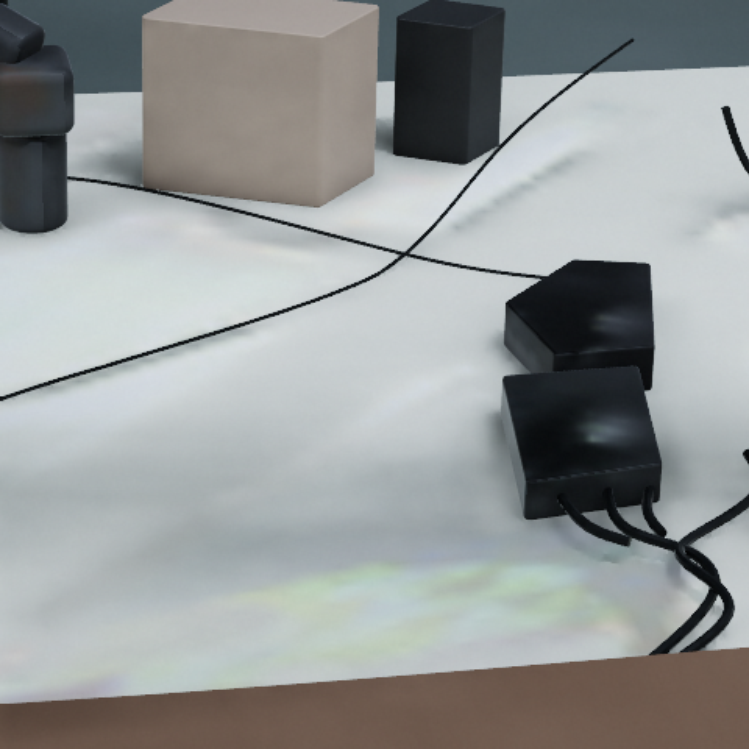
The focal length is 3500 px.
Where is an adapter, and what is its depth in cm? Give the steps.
Pixel: (554, 434)
Endpoints: (508, 449), (653, 429)
Size in the image = √((653 - 508)² + (449 - 429)²) = 146 px
Real size ≈ 7.1 cm
Depth = focal length × real size / size in the image = 3500 × 7.1 / 146 = 170.2 cm
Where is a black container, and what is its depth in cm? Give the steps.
Pixel: (437, 122)
Endpoints: (395, 80), (502, 84)
Size in the image = √((502 - 395)² + (84 - 80)²) = 107 px
Real size ≈ 6.5 cm
Depth = focal length × real size / size in the image = 3500 × 6.5 / 107 = 212.6 cm
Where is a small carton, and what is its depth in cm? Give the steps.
Pixel: (278, 99)
Endpoints: (142, 103), (376, 103)
Size in the image = 376 - 142 = 234 px
Real size ≈ 13.2 cm
Depth = focal length × real size / size in the image = 3500 × 13.2 / 234 = 197.4 cm
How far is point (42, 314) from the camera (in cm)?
182.5
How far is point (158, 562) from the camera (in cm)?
160.5
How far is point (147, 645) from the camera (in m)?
1.54
